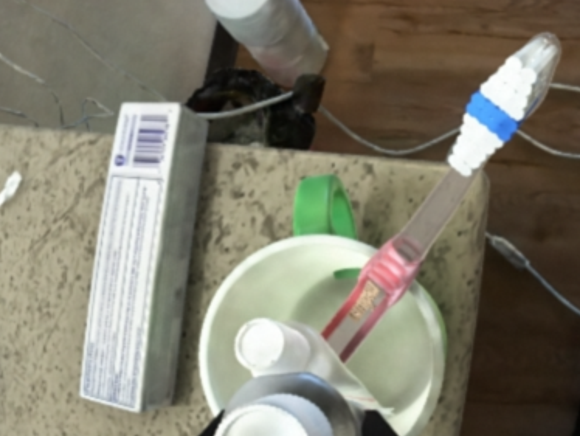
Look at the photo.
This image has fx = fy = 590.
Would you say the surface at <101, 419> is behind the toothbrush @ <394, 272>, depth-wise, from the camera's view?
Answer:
yes
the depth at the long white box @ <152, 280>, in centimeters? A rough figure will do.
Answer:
26 cm
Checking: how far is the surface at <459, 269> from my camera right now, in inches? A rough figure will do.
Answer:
10 in
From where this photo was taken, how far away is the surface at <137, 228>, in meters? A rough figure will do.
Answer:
0.26 m
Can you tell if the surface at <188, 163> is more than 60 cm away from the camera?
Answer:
no
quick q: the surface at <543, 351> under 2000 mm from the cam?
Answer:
yes
